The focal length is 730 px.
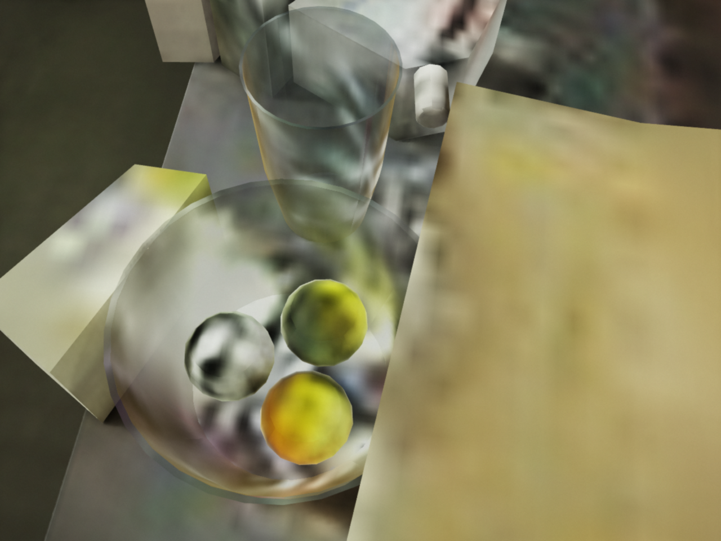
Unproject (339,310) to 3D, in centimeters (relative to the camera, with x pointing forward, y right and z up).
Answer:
(32.9, -1.0, -1.8)

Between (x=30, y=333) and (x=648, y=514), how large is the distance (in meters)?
0.234

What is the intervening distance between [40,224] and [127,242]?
0.305m

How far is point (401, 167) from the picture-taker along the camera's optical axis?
41.9 centimetres

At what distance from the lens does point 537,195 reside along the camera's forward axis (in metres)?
0.267

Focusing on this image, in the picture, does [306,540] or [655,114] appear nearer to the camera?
[306,540]

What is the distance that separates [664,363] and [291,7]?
26.9 cm

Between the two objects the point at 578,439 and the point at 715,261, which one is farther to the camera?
the point at 715,261

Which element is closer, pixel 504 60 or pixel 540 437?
pixel 540 437

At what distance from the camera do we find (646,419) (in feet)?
0.752

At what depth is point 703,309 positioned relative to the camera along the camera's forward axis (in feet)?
0.813

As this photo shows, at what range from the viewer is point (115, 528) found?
323 mm

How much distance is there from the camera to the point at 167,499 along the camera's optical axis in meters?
0.329

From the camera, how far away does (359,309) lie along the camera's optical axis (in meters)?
0.337

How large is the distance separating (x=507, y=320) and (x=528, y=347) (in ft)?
0.037

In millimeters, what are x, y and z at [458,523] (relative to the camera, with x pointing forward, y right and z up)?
(213, 29, -74)

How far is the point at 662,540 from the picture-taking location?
0.697 ft

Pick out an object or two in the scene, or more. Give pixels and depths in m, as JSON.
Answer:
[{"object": "lemon", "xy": [301, 421], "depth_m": 0.304}, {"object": "mottled gray sphere", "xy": [231, 361], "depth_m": 0.317}, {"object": "clear container", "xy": [304, 79], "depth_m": 0.355}]
